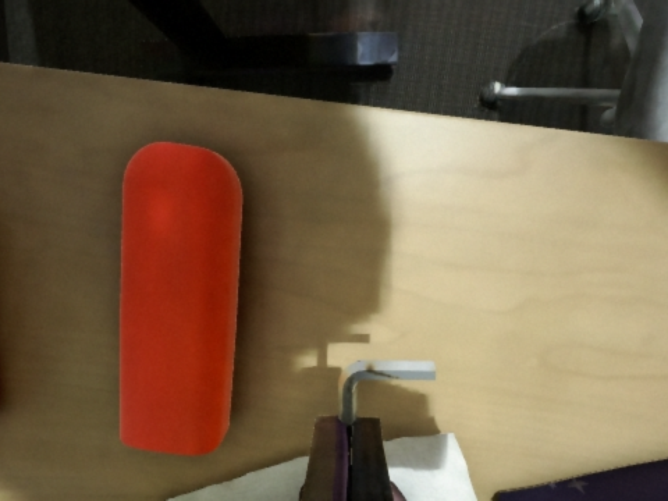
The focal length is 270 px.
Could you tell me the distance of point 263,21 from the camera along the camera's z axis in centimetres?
79.5

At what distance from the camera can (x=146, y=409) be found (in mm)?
104

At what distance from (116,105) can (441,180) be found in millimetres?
129

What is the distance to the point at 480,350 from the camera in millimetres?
112

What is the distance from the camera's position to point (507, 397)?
0.114 metres

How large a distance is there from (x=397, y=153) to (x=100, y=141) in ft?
0.381

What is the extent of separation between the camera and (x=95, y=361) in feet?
0.412

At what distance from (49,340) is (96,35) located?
1143 mm

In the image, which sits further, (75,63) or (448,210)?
(75,63)

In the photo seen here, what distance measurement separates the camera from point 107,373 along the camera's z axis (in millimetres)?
126

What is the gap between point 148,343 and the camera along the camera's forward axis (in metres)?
0.099

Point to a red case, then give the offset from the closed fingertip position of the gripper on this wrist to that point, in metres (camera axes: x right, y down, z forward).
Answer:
(162, 344), offset (-0.064, -0.018, 0.032)

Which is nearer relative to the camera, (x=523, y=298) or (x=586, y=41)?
(x=523, y=298)

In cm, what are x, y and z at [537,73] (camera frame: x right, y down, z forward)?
(61.9, -53.2, 75.7)

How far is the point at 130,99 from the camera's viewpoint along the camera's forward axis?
10.6 cm

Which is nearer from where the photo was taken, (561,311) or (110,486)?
(561,311)

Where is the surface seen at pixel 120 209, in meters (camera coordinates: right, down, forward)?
(-0.085, -0.017, 0.113)

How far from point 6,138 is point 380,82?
872mm
